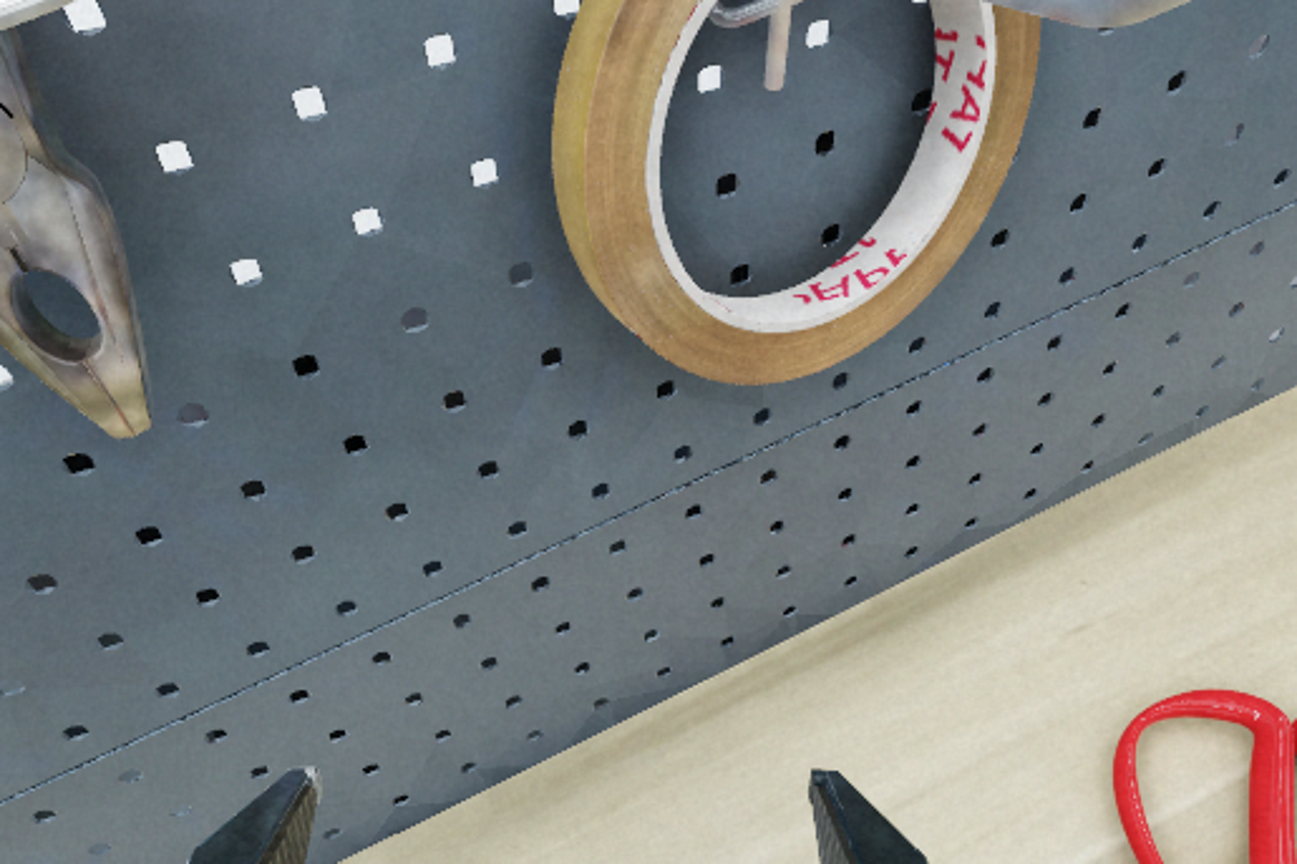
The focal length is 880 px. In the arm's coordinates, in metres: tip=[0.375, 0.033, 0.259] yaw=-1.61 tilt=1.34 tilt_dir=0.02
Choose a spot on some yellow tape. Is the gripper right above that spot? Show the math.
Yellow tape: at (623, 81)
Going straight down, the gripper lands: below the picture
Error right in the picture ~ 0.023 m
Error up in the picture ~ 0.091 m
Picture right, in the arm's axes = (cos(yaw), sin(yaw)) = (cos(-1.61), sin(-1.61)) = (-0.039, -0.999)
Picture up, in the arm's axes = (-sin(yaw), cos(yaw)) = (0.999, -0.039)
Move = error right * picture right + error up * picture up = 0.023 * (-0.039, -0.999) + 0.091 * (0.999, -0.039) = (0.090, -0.027) m
Goal = tip + move = (0.375, 0.033) + (0.090, -0.027) = (0.465, 0.006) m
Distance to move = sqrt(0.090**2 + (-0.027)**2) = 0.094 m
Lined up (within 0.02 m)? 0.094 >= 0.02, so no
